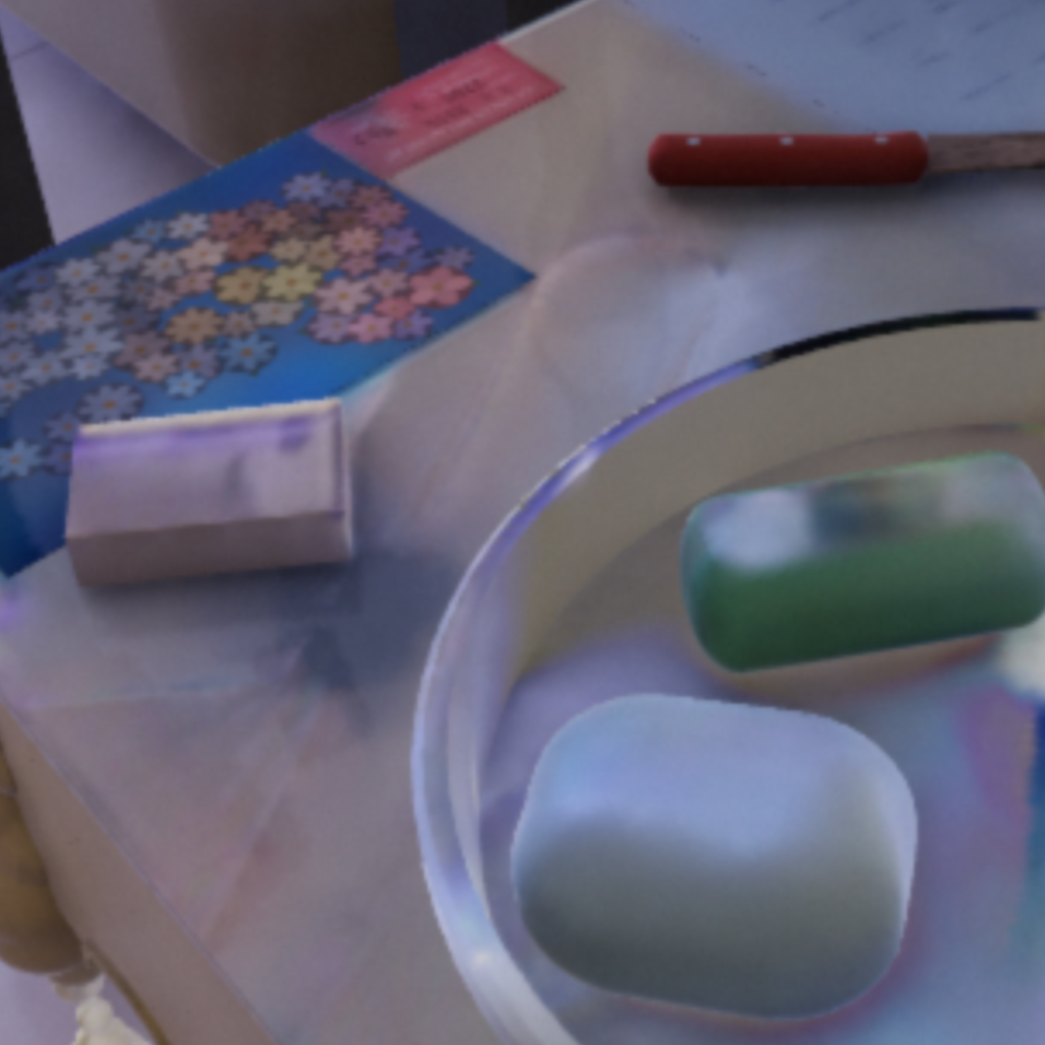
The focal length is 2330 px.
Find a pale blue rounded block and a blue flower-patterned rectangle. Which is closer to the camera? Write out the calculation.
Pale blue rounded block: at (808, 819), depth: about 51.0 cm
Blue flower-patterned rectangle: at (236, 308), depth: about 86.5 cm
Comparison: 51.0 < 86.5
Closer to the camera: pale blue rounded block
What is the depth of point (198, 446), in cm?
77.2
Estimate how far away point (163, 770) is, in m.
0.702
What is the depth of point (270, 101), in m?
1.562
